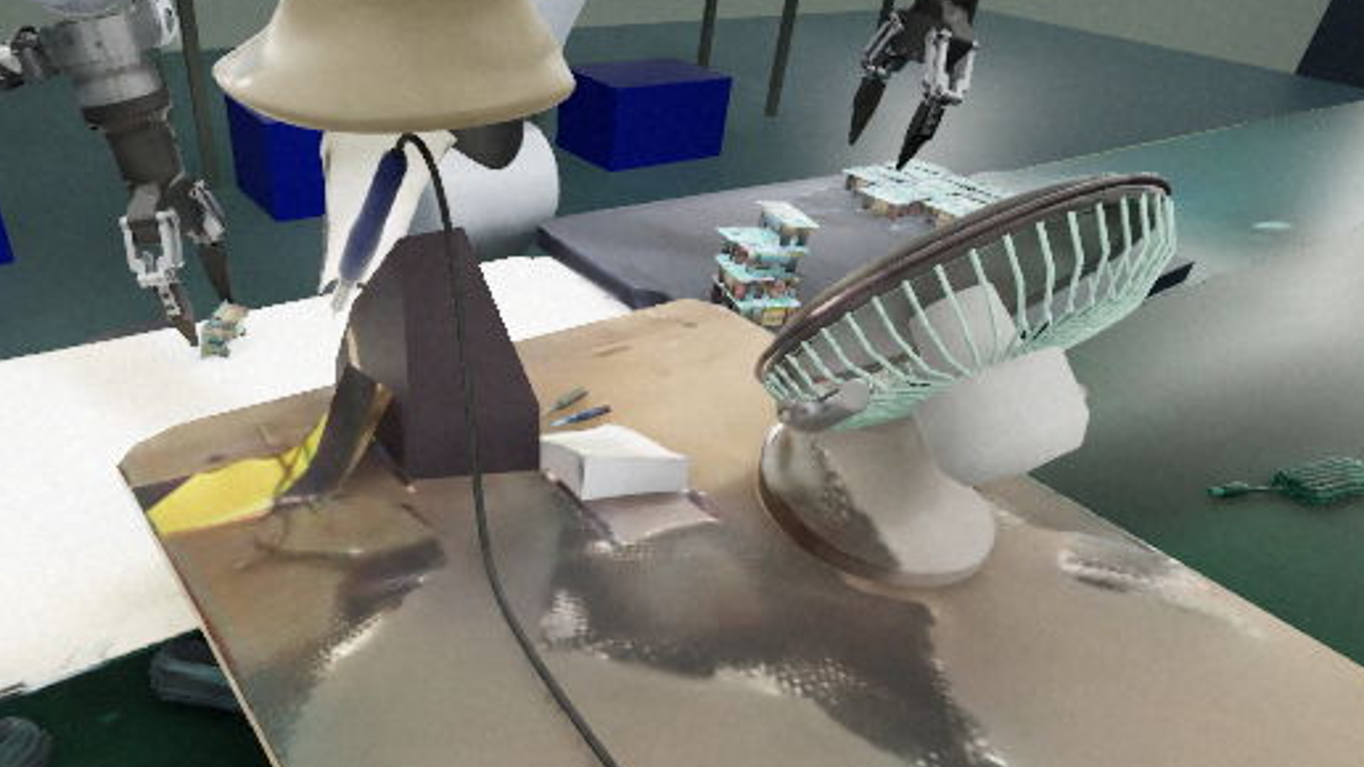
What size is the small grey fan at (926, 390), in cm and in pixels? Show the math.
Physical size ≈ 22.4 cm
Edge pixels: (799, 547), (1103, 175)
Size in pixels = √((1103 − 799)² + (547 − 175)²) = 480 px
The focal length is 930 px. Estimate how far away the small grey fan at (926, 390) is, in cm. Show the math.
Depth = focal length × physical size / size in pixels = 930 × 22.4 / 480 = 43.4 cm
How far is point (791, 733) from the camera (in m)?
0.409
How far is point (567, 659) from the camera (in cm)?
43.7
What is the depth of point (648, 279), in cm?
96.6
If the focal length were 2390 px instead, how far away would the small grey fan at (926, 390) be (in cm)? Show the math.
Depth = focal length × physical size / size in pixels = 2390 × 22.4 / 480 = 111.5 cm
